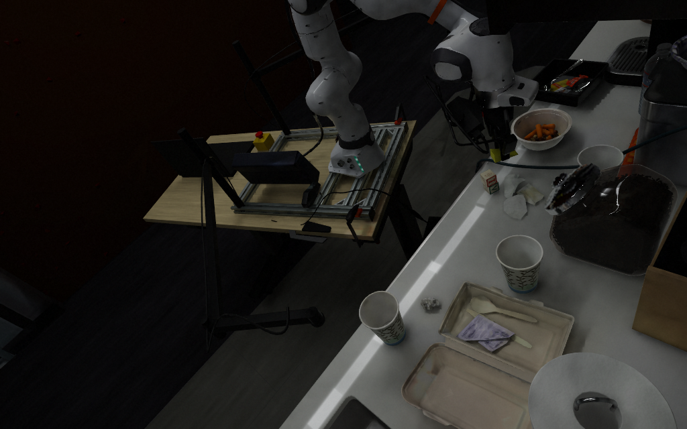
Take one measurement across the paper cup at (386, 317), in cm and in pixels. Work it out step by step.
Physical size ≈ 8.1 cm
Opposite edges: (363, 324), (400, 314)
Apparent size = sqrt((400 - 363)^2 + (324 - 314)^2) = 38 px
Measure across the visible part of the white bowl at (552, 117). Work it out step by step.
Physical size ≈ 14.7 cm
Opposite edges: (523, 144), (558, 109)
Apparent size = sqrt((558 - 523)^2 + (144 - 109)^2) = 49 px
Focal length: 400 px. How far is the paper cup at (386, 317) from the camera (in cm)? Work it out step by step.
Distance from the camera = focal length * physical size / apparent size = 400 * 8.1 / 38 = 85.3 cm
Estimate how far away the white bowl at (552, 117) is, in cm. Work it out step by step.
Distance from the camera = focal length * physical size / apparent size = 400 * 14.7 / 49 = 120.0 cm
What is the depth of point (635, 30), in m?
1.329
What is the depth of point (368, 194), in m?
1.391
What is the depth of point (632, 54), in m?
1.194
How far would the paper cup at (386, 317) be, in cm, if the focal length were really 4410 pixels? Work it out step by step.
Distance from the camera = focal length * physical size / apparent size = 4410 * 8.1 / 38 = 940.0 cm
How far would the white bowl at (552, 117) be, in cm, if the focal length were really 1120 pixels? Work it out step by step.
Distance from the camera = focal length * physical size / apparent size = 1120 * 14.7 / 49 = 336.0 cm
